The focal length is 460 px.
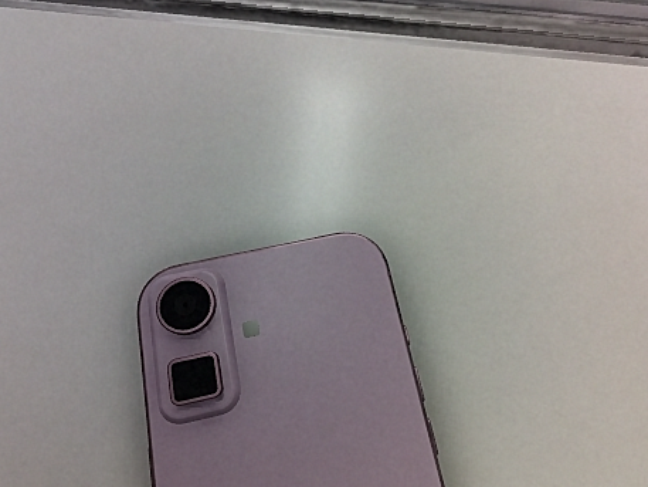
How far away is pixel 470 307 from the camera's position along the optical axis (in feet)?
0.479

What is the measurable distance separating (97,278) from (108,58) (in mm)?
87

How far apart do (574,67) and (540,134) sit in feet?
0.111

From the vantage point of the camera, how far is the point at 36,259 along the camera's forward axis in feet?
0.517

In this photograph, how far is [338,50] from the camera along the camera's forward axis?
0.590 ft

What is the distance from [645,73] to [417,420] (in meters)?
0.158

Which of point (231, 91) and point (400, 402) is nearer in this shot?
point (400, 402)

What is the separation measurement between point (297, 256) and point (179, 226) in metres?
0.049

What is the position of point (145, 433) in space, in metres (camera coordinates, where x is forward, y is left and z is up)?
(0.138, 0.052, -0.056)

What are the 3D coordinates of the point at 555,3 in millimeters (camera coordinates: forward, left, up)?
(194, -99, 102)

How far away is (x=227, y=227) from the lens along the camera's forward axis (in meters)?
0.158

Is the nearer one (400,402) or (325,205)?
(400,402)

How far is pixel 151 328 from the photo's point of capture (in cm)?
12.8

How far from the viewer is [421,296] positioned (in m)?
0.148

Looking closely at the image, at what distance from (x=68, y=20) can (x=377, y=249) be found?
0.509ft

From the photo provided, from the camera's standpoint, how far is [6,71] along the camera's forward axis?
18.2cm

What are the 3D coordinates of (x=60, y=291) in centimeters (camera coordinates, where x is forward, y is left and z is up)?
(15.3, 8.4, -1.6)

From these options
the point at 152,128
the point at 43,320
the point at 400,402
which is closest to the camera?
the point at 400,402

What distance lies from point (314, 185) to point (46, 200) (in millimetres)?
92

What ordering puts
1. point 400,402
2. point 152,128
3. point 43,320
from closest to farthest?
point 400,402 < point 43,320 < point 152,128

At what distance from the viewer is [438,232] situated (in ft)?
0.507

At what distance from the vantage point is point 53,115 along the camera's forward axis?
0.175 meters

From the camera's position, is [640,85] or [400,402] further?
[640,85]
